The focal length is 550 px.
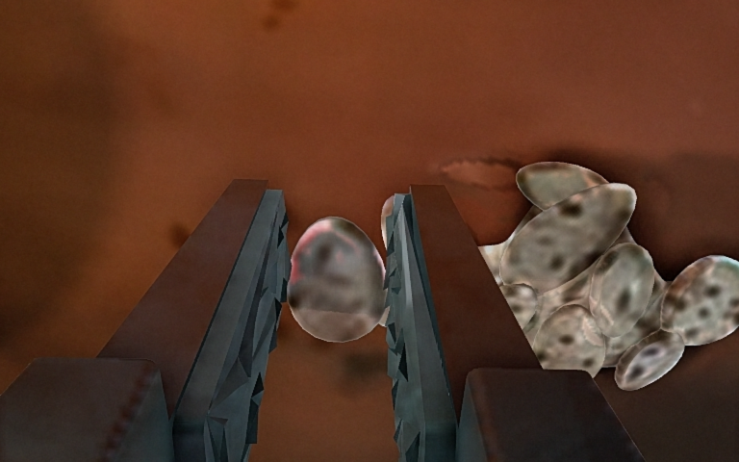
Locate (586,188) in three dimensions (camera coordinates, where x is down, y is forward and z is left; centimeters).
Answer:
(-0.8, 9.8, -3.9)

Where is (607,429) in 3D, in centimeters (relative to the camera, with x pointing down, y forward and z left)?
(1.0, 2.8, -1.2)

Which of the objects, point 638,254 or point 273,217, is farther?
point 638,254

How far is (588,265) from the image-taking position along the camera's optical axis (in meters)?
0.100

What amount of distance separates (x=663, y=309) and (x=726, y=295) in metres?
0.013

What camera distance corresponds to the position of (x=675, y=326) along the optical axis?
106mm

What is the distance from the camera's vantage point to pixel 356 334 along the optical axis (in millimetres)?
75

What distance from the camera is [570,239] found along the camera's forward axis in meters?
0.099

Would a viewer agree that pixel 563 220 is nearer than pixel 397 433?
No

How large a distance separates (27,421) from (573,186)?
0.091 metres

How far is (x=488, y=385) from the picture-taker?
3.0 centimetres

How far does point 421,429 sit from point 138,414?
0.018 meters

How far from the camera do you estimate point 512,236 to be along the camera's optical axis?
0.342 feet

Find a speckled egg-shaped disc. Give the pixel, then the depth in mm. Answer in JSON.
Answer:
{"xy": [331, 249], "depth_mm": 71}

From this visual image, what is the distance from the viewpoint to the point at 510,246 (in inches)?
3.92

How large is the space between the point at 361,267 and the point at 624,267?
0.055 meters

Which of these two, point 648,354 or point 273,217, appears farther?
point 648,354

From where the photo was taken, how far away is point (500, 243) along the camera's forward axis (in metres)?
0.105
